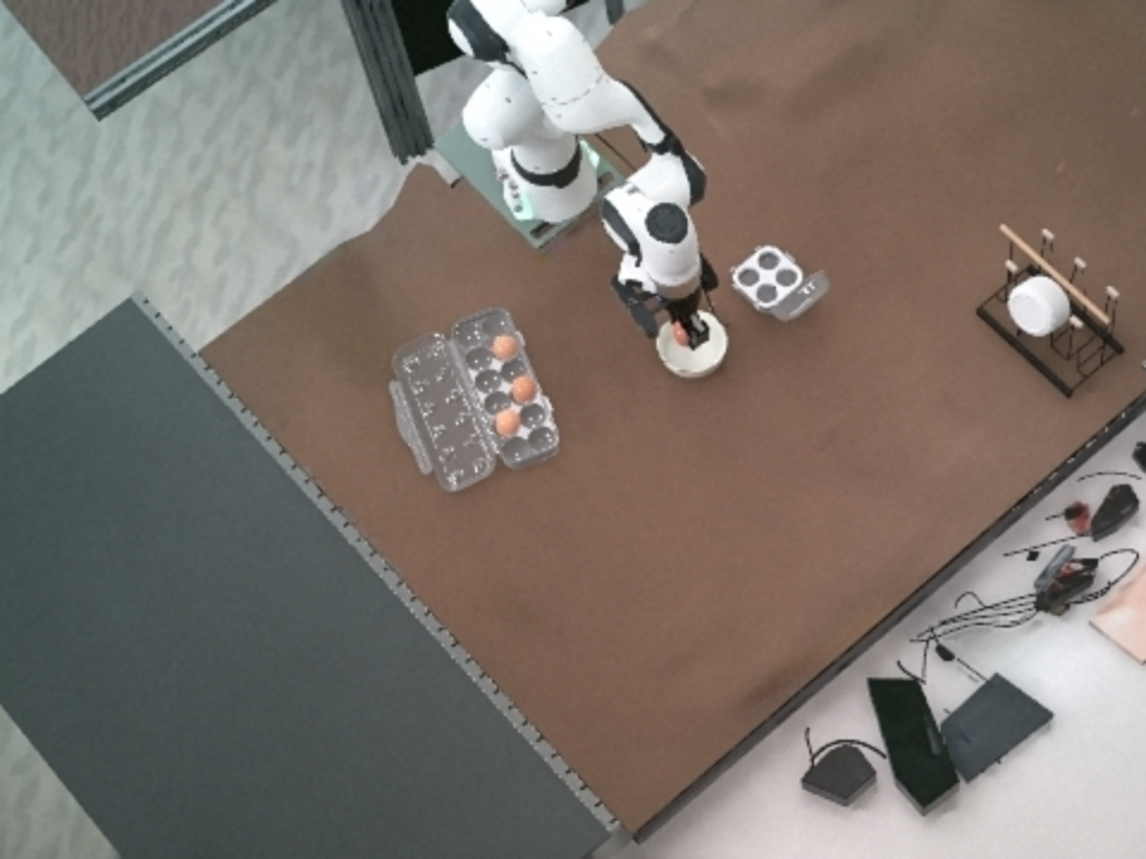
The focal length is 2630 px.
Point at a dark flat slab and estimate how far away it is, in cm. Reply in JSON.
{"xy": [984, 728], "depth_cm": 425.8}
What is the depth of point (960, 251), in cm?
454.5
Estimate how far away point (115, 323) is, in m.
4.65
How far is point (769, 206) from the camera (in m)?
4.62
